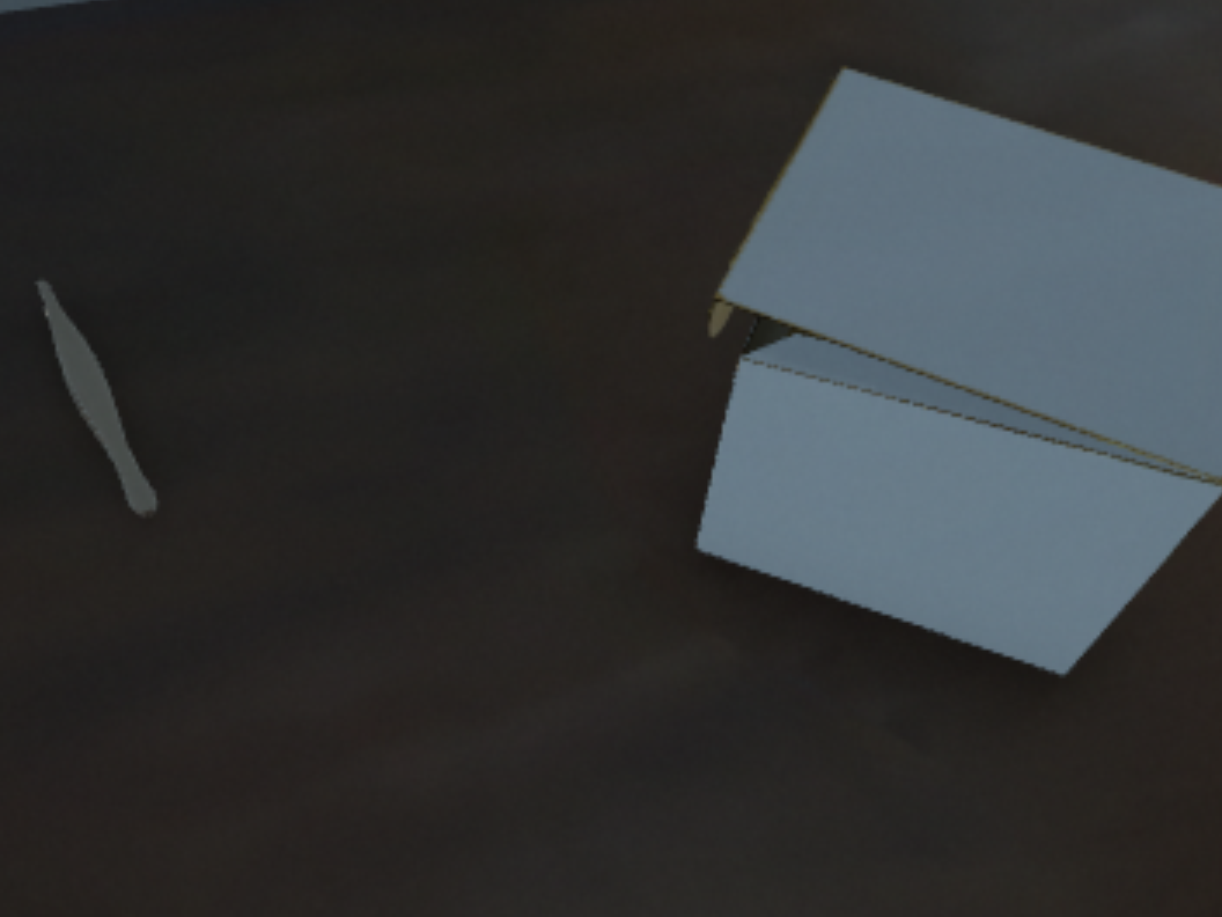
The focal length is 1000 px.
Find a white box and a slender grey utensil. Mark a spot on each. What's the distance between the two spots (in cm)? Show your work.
White box: at (1046, 470), depth ≈ 18.6 cm
Slender grey utensil: at (67, 345), depth ≈ 26.4 cm
Difference in the image plane ≈ 22.7 cm
Depth difference = 26.4 − 18.6 = 7.8 cm
Total distance = √(difference in the image plane² + depth difference²) = √(22.7² + 7.8²) = 24.0 cm
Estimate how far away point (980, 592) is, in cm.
21.8
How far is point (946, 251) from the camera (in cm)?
20.6
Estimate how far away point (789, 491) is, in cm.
21.7
